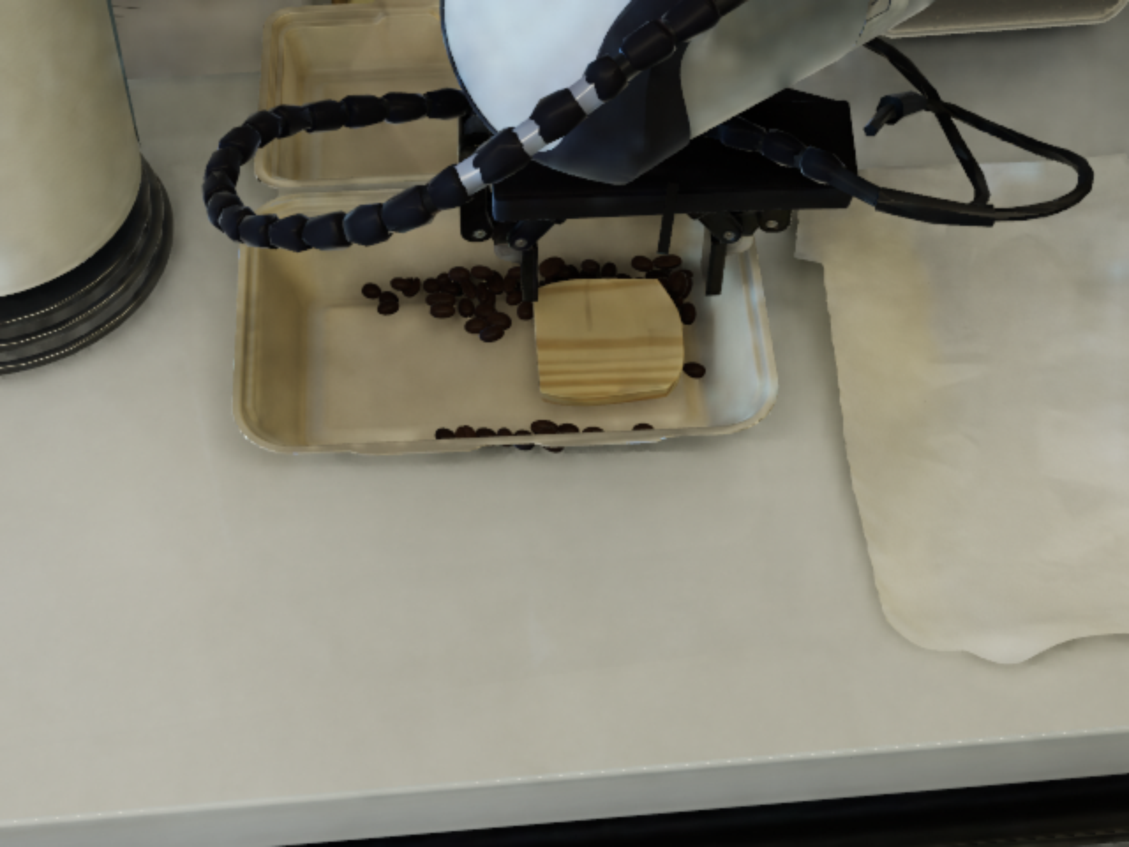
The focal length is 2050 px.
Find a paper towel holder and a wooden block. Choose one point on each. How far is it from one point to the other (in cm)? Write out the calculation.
Paper towel holder: at (108, 254), depth ≈ 95.6 cm
Wooden block: at (625, 352), depth ≈ 93.6 cm
Offset in the image plane ≈ 24.5 cm
Depth offset = 95.6 - 93.6 = 2.0 cm
Straight-line distance = sqrt(offset in the image plane^2 + depth offset^2) = sqrt(24.5^2 + 2.0^2) = 24.6 cm
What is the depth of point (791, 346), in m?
0.96
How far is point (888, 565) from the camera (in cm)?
87.6
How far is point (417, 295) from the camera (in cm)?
97.6
